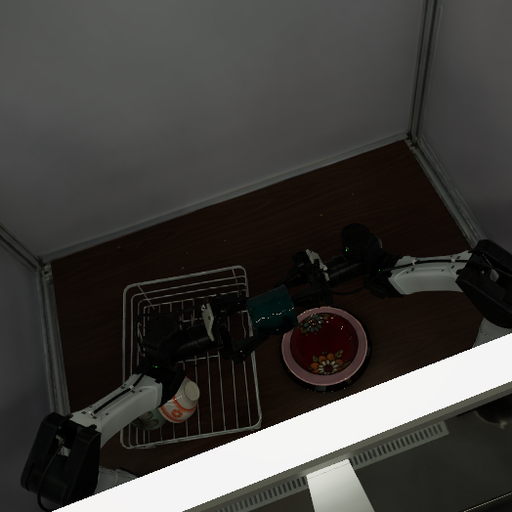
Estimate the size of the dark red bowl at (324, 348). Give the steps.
Physical span ~ 16.0 cm
Edge pixels: (290, 343), (358, 343)
Span in pixels = 358 - 290 = 68 px
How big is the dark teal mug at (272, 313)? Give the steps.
Physical span ~ 8.7 cm
Edge pixels: (251, 322), (293, 305)
Span in pixels = sqrt((293 - 251)**2 + (322 - 305)**2) = 45 px
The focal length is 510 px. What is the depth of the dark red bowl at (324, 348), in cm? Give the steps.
Depth = focal length * physical span / span in pixels = 510 * 16.0 / 68 = 120.0 cm
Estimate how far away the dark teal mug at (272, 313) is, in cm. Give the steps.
Depth = focal length * physical span / span in pixels = 510 * 8.7 / 45 = 98.6 cm
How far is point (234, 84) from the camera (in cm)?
122.2
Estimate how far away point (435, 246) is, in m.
1.349
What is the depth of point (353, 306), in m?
1.296
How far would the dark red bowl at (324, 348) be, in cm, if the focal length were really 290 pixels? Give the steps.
Depth = focal length * physical span / span in pixels = 290 * 16.0 / 68 = 68.2 cm
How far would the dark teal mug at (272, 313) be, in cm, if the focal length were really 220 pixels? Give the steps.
Depth = focal length * physical span / span in pixels = 220 * 8.7 / 45 = 42.5 cm
